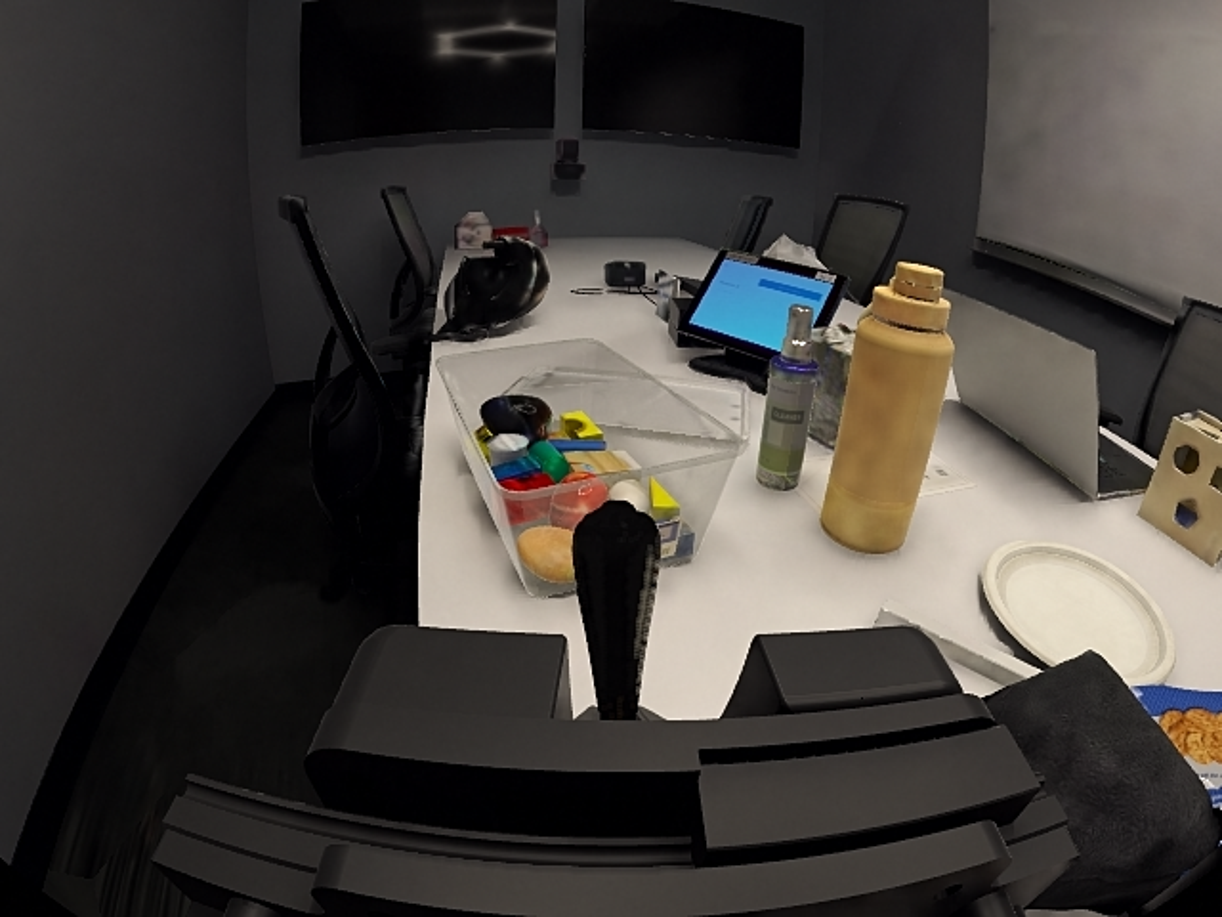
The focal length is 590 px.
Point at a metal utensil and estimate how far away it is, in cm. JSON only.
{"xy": [621, 623], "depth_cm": 13.4}
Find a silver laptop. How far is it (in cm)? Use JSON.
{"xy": [1007, 360], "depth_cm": 68.0}
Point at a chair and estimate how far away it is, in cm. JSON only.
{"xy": [373, 442], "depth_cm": 107.7}
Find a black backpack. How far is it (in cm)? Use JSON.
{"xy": [480, 293], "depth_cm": 111.0}
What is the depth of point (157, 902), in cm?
65.1
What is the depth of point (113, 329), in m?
1.268
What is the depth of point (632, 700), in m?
0.140
